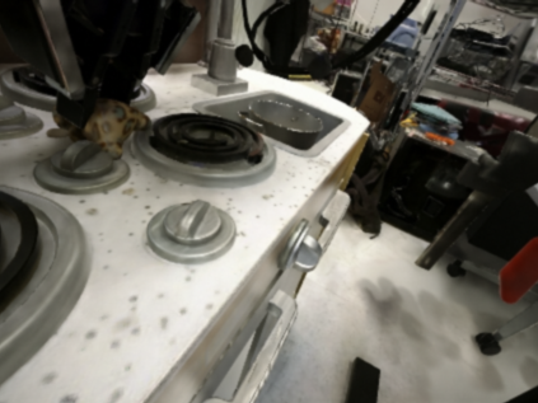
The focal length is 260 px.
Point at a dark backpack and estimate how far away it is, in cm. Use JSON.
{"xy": [361, 192], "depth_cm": 117.6}
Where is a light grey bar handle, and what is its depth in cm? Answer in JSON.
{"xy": [243, 371], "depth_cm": 43.5}
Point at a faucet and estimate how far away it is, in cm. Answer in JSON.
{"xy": [224, 6], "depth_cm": 37.8}
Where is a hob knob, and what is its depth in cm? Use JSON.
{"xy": [65, 160], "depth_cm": 16.6}
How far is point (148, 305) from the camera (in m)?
0.124
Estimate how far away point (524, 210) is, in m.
1.219
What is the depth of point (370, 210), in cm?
120.7
